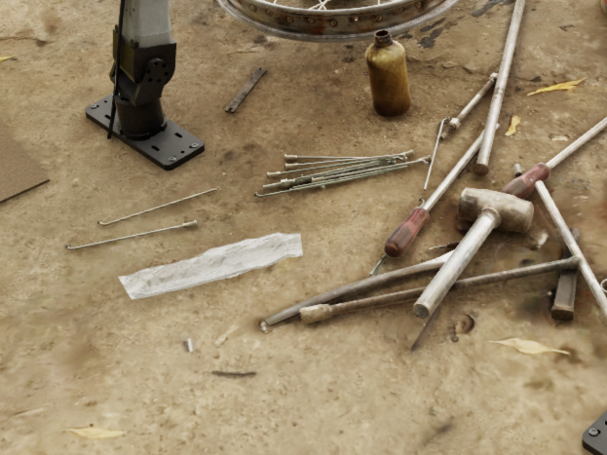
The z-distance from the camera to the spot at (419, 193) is 5 feet.
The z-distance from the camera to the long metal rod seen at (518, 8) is 6 feet.
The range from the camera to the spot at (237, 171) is 5 feet.
